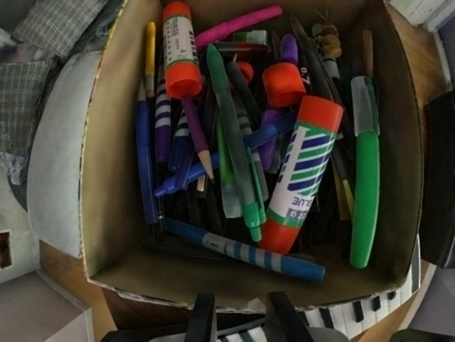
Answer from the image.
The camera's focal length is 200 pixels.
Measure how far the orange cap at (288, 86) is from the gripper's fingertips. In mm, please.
Around 122 millimetres.
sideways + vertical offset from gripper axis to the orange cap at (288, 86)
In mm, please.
Right by 31 millimetres and up by 113 millimetres.
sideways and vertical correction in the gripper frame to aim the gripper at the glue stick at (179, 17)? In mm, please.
Left by 47 millimetres and up by 194 millimetres.
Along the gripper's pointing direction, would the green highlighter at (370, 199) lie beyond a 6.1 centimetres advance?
Nope.
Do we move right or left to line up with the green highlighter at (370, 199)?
Right.
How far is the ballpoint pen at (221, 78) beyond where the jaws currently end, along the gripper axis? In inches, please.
Around 1.6 inches.
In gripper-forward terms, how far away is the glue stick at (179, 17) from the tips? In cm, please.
Around 4.7 centimetres.
